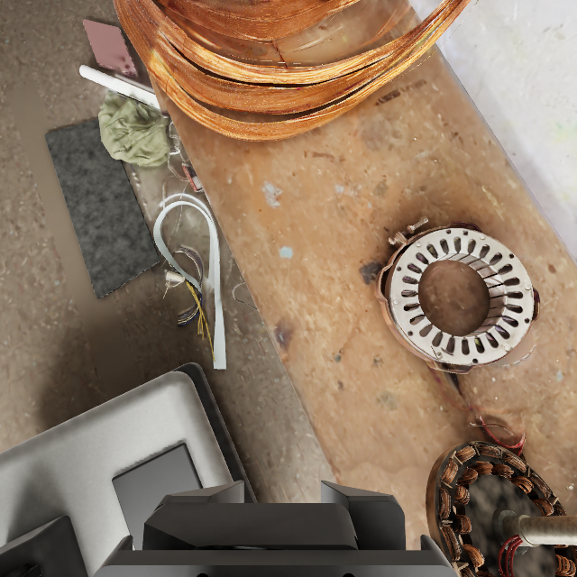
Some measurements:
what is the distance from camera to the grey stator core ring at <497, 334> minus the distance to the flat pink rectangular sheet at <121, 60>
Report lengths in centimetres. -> -67.2 cm
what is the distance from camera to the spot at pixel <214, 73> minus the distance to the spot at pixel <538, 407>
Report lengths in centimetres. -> 7.3 cm
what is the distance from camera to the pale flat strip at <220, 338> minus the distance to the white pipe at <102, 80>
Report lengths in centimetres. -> -12.8 cm
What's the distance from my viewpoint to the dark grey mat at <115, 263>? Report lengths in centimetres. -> 86.4 cm
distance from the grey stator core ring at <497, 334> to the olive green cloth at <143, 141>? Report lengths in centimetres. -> 96.2 cm
